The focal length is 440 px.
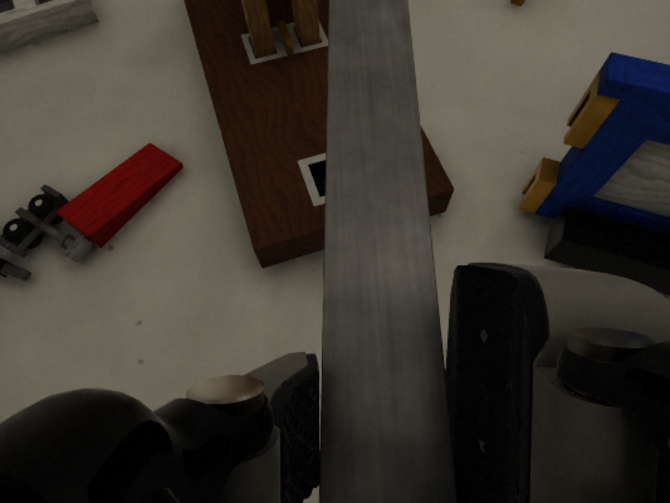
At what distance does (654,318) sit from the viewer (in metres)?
0.054

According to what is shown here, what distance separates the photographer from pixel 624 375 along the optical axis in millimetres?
40

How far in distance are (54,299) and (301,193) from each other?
5.74 inches

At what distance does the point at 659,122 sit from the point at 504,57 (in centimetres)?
16.3

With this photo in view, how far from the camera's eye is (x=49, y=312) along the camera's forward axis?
0.783 ft

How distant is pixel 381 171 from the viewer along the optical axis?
4.15 inches

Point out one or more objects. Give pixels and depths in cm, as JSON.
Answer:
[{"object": "wooden post", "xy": [260, 18], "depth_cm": 25.6}, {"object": "wedge", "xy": [98, 211], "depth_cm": 24.9}, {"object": "long grey beam", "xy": [371, 155], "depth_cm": 10.8}]

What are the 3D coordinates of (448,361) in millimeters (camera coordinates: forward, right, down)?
(89, 23, 22)

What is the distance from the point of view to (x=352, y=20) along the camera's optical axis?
0.129 meters

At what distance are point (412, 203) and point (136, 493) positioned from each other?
8.6 cm

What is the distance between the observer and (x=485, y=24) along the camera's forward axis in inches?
12.73

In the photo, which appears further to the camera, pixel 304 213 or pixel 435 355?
pixel 304 213

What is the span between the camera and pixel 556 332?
0.177 feet

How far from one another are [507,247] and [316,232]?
109 mm

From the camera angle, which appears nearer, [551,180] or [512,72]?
[551,180]

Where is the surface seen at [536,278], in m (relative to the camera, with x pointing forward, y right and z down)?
(0.060, 0.027, 0.004)

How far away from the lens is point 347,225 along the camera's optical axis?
0.325 ft

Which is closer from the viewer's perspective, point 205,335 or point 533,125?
point 205,335
